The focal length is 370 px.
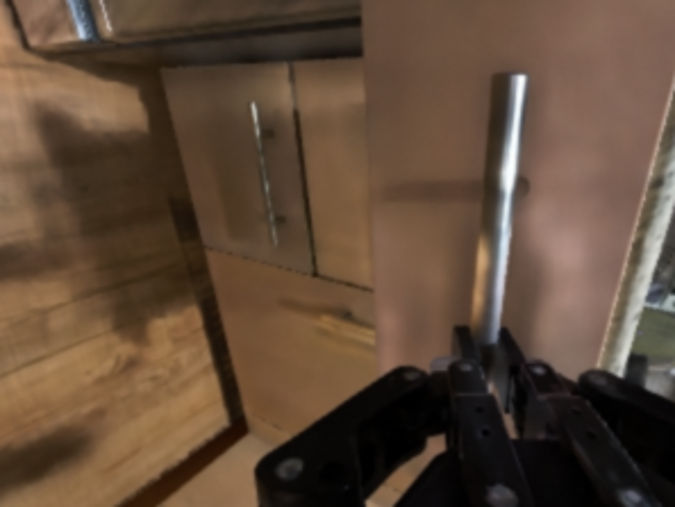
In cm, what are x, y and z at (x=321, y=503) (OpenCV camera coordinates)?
(-0.2, 5.2, 7.4)

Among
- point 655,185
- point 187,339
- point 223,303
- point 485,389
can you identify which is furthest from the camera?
point 187,339

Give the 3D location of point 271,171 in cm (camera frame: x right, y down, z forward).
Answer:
(-8.1, -11.6, 60.8)

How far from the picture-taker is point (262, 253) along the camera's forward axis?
688 mm

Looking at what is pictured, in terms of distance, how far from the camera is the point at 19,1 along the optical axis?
65.0 centimetres

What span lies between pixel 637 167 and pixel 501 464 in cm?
11.6

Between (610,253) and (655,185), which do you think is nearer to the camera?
(610,253)

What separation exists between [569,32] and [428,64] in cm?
5.6

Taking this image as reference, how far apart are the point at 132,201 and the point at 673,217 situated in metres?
0.884

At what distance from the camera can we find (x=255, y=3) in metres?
0.374

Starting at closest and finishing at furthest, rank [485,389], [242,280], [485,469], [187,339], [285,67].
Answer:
[485,469] < [485,389] < [285,67] < [242,280] < [187,339]

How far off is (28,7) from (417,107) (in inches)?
26.73

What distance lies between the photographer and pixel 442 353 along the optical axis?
19.6 cm

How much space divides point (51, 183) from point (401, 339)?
734 mm

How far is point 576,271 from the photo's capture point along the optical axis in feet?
0.444

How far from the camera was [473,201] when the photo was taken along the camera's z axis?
15.9 centimetres

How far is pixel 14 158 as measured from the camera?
0.717 metres

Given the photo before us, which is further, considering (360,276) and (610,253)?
(360,276)

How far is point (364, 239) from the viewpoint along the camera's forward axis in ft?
1.746

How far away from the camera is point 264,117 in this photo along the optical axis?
582 mm

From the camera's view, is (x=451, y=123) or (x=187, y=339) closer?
(x=451, y=123)

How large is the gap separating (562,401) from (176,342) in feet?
3.149

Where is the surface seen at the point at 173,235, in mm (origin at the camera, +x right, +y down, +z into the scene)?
(-318, -27, 902)
